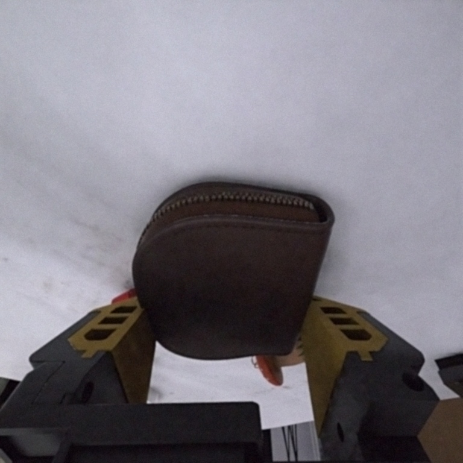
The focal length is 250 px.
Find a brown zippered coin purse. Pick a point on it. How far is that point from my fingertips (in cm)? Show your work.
Where the fingertips would meet: pixel (229, 302), depth ≈ 15.2 cm
Brown zippered coin purse: pixel (261, 266), depth ≈ 10.6 cm
Ahead = object depth - fingertip depth = 10.6 - 15.2 = -4.6 cm
Right of the fingertips ≈ 1.4 cm
Down from the fingertips ≈ -2.8 cm
Straight-line distance = √(ahead² + right² + down²) = √((-4.6)² + 1.4² + (-2.8)²) = 5.6 cm
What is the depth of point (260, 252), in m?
0.103
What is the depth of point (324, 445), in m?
0.109
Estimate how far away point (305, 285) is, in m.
0.116
